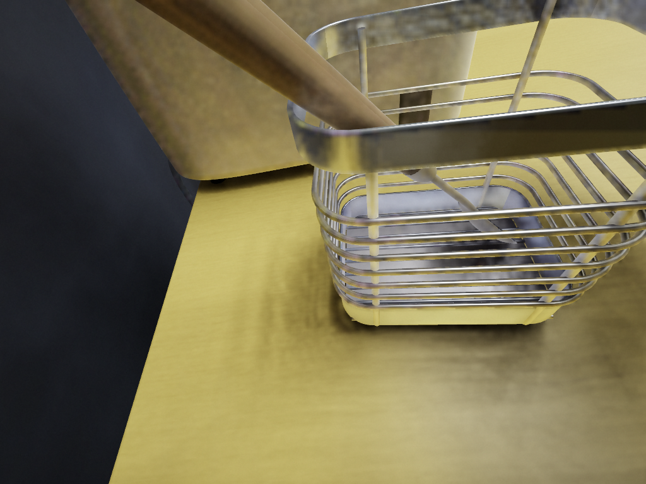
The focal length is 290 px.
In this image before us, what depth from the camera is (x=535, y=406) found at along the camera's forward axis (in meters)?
0.11

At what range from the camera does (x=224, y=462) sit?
0.11 m

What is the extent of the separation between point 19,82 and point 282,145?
1.025 feet

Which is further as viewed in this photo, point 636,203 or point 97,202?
point 97,202

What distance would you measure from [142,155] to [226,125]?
1.515ft

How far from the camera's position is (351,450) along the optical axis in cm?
10.9

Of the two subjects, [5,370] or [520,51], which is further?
[520,51]

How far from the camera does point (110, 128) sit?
0.45 m

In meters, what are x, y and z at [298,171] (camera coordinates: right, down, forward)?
(-0.019, -0.055, 0.225)

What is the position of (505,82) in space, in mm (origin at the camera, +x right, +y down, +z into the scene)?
(166, -145, 261)

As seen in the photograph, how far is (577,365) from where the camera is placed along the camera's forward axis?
115 millimetres

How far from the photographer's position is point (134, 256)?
1.394 feet

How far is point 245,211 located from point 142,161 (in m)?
0.45

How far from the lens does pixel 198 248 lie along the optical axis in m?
0.19

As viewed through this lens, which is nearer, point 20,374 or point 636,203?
point 636,203

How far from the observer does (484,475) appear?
0.10 m

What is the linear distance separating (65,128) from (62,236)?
14.1cm

